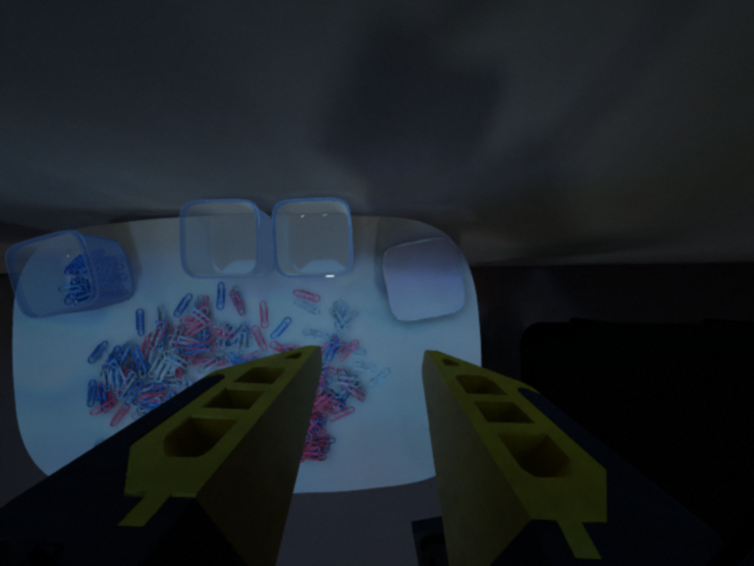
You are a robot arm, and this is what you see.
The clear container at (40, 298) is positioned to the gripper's left.
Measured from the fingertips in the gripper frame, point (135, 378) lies 267 mm to the left, 135 mm down and 93 mm forward.
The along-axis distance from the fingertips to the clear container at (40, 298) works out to 114 mm.
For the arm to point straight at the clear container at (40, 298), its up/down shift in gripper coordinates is 45 mm down.
